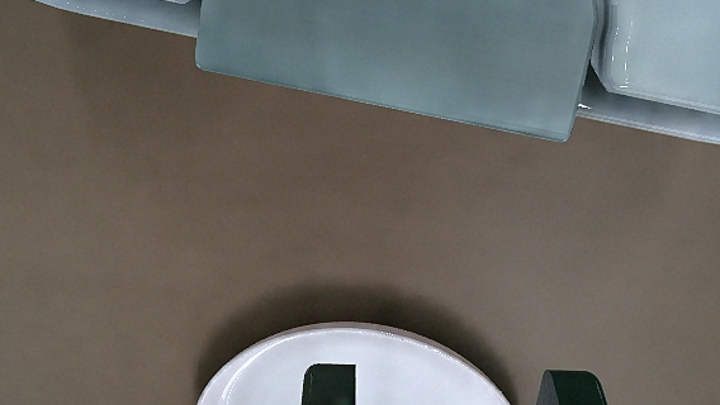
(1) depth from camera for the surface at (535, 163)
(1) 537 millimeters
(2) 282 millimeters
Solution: 2
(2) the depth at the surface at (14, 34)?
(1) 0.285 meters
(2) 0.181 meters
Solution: 1
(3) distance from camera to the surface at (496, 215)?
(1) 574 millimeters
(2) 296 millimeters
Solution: 2
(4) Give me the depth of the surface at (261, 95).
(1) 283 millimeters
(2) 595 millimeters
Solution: 1
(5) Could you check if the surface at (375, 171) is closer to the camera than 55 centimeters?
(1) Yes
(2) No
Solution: 1
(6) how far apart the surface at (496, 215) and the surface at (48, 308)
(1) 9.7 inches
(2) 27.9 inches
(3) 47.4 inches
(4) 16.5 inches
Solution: 1
